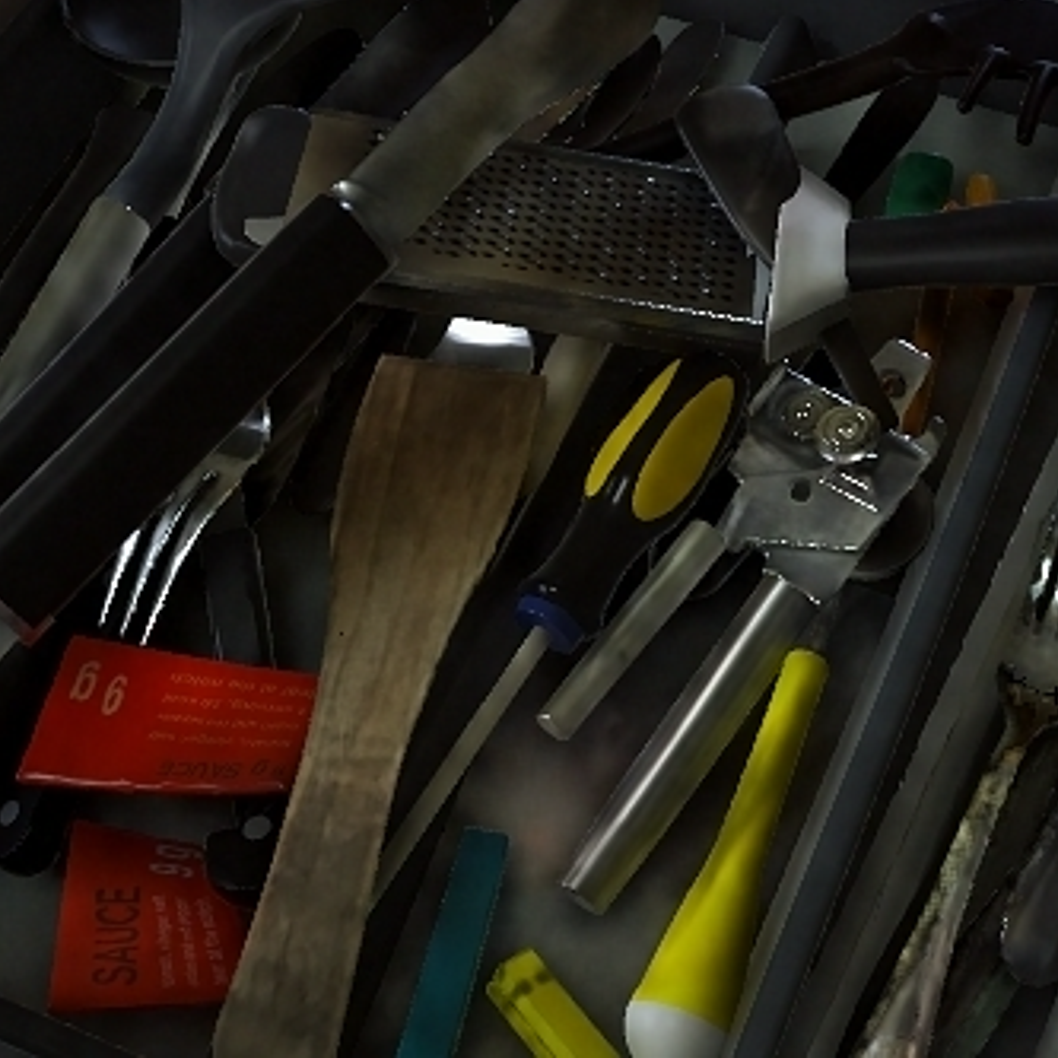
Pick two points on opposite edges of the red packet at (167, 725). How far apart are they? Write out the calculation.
Actual size ≈ 3.8 cm
Edge pixels: (156, 793), (179, 655)
Size in the image = √((179 − 156)² + (793 − 655)²) = 140 px
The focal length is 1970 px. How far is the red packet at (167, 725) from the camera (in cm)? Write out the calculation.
Distance = focal length × actual size / size in the image = 1970 × 3.8 / 140 = 53.5 cm
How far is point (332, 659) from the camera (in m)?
0.503
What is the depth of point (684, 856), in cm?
50.8
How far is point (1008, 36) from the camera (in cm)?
60.5
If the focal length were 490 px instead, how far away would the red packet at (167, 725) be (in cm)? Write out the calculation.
Distance = focal length × actual size / size in the image = 490 × 3.8 / 140 = 13.3 cm
